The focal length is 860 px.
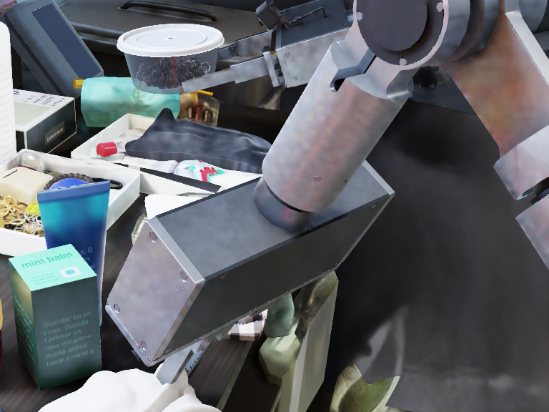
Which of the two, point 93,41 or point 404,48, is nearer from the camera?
point 404,48

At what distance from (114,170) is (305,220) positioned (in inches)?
18.21

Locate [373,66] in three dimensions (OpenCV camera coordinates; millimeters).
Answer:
(45, -63, 385)

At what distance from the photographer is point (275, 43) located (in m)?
0.892

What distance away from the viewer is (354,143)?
401mm

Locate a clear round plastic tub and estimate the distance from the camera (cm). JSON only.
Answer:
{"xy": [166, 61], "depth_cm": 89.2}

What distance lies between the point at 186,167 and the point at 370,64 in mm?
491

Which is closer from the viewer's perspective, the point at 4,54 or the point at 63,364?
the point at 63,364

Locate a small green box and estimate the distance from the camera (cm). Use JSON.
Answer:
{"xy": [68, 284], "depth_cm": 57.3}

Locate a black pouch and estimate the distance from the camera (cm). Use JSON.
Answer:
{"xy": [162, 131], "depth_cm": 92.1}

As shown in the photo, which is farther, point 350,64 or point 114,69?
point 114,69

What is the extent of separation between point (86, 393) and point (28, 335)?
61 millimetres

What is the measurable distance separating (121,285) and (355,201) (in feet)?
0.461

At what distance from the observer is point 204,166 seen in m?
0.863

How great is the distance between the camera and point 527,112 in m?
0.377

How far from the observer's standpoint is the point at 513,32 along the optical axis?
1.221 ft

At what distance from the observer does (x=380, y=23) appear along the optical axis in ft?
1.225

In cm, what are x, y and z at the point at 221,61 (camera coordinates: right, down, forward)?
(-7.3, -20.2, 119.3)

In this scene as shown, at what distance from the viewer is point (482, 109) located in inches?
15.46

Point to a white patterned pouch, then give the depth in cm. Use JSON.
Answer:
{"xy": [212, 176], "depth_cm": 85.4}

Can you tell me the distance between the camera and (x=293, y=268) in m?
0.489
